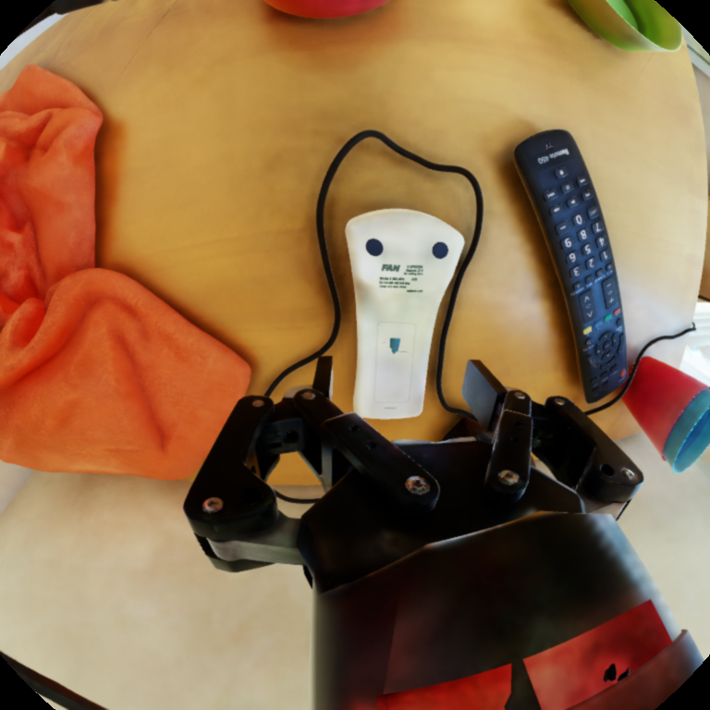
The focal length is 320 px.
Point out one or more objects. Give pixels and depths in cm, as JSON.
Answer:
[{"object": "red cup", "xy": [665, 385], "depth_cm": 17.8}, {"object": "black remote control", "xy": [539, 155], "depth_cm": 14.3}, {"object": "white fan remote control", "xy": [400, 268], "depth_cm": 15.5}, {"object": "black cable", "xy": [342, 151], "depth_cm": 13.2}]

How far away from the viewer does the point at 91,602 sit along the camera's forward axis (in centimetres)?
15.0

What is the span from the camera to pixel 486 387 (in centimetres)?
13.9

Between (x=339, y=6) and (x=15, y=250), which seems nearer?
(x=339, y=6)

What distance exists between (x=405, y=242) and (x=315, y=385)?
0.264ft

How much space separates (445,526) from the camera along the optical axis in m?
0.07

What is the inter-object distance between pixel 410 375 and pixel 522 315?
0.10 metres

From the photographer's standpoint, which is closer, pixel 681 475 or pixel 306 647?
pixel 306 647

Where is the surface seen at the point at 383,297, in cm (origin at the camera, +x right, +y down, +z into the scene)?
(1.5, -3.1, 16.8)

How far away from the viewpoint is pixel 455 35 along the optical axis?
0.410ft

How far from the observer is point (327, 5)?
97 millimetres

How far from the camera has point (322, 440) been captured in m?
0.10

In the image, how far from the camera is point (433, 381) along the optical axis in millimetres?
229

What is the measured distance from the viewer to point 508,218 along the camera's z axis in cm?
18.0

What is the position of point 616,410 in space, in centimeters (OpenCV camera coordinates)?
(27.2, 5.8, 25.2)

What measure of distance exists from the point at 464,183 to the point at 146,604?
0.39 m

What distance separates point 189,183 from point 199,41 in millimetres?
109

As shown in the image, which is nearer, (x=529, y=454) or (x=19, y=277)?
(x=529, y=454)
